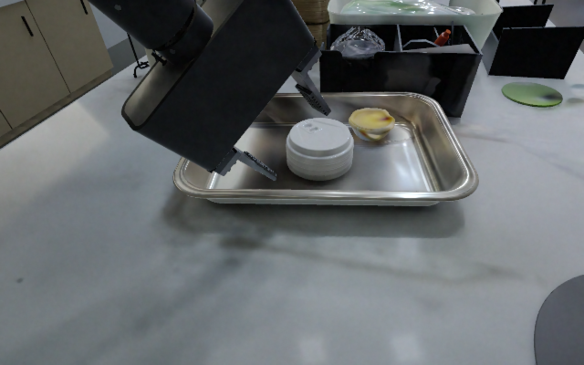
range point (160, 68) to the green coaster at (539, 99): 629 millimeters.
nearer to lens (the green coaster at (539, 99) / the white cup lid at (328, 147)): The white cup lid.
viewer distance to point (160, 68): 252 millimeters.
depth to the yellow egg tart at (376, 123): 519 millimeters.
